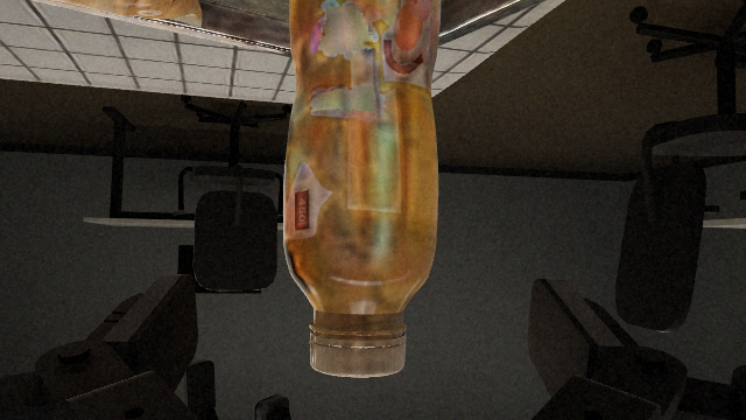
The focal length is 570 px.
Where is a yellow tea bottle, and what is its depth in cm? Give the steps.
Location: (371, 77)
Endpoints: (284, 168), (438, 170)
Span in pixels = sqrt((438 - 284)^2 + (170 - 168)^2) = 154 px
Physical span ≈ 6.1 cm
Depth = focal length * physical span / span in pixels = 570 * 6.1 / 154 = 22.6 cm
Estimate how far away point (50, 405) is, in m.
0.090
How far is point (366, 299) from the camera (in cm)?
21.8
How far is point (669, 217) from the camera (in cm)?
188.9
